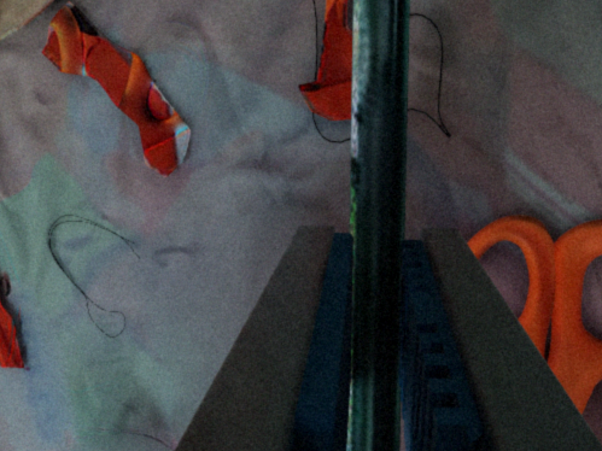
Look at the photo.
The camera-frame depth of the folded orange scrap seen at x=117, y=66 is 214 mm.
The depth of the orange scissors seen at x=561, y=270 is 152 mm.
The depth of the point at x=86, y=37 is 219 mm.
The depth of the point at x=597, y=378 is 146 mm.
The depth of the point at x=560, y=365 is 150 mm.
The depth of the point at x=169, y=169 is 205 mm.
